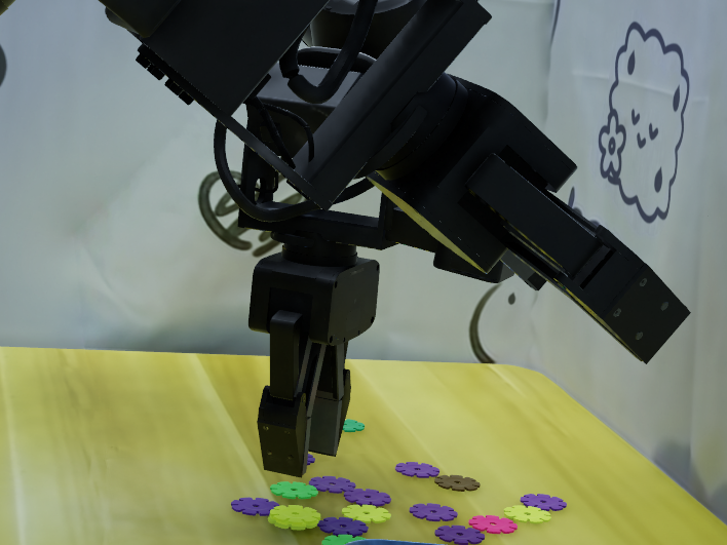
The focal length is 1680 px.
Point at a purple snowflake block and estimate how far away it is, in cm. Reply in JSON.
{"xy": [451, 534], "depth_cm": 108.8}
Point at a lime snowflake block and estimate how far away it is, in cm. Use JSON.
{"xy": [280, 511], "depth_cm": 108.2}
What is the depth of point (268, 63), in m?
0.606
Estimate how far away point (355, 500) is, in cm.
113.4
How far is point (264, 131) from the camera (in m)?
1.015
